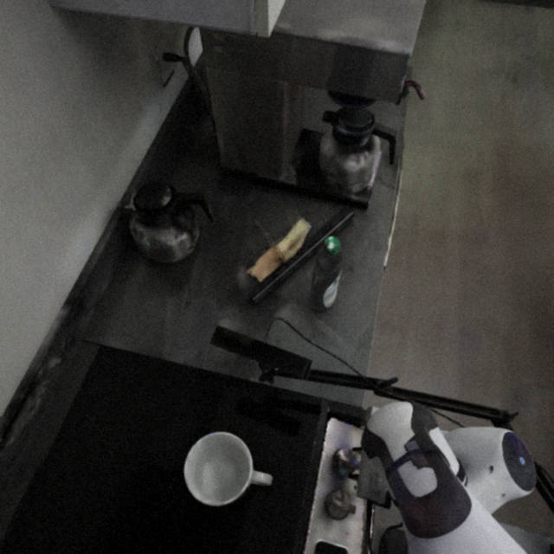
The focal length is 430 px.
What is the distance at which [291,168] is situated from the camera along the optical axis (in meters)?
1.199

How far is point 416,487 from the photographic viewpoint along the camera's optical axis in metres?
0.404

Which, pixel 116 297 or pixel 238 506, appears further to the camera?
pixel 116 297

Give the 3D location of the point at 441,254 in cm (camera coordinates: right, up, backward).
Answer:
(83.6, 11.2, -220.3)

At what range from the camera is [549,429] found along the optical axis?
176.7 cm

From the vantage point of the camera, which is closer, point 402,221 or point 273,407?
point 273,407

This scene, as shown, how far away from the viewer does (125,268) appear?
1.083m

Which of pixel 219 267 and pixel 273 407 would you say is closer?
pixel 273 407

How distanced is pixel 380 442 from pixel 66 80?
815 millimetres

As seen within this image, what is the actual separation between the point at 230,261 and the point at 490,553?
0.847 m

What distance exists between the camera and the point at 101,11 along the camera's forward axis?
2.356 feet

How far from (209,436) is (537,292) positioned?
1.902 meters

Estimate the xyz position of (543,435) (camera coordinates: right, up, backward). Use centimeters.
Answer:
(107.5, -64.2, -175.5)

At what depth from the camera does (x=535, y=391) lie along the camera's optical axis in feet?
6.057

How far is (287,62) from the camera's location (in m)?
0.880

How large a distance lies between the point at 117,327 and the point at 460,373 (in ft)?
4.914

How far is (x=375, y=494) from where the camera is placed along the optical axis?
2.057 feet
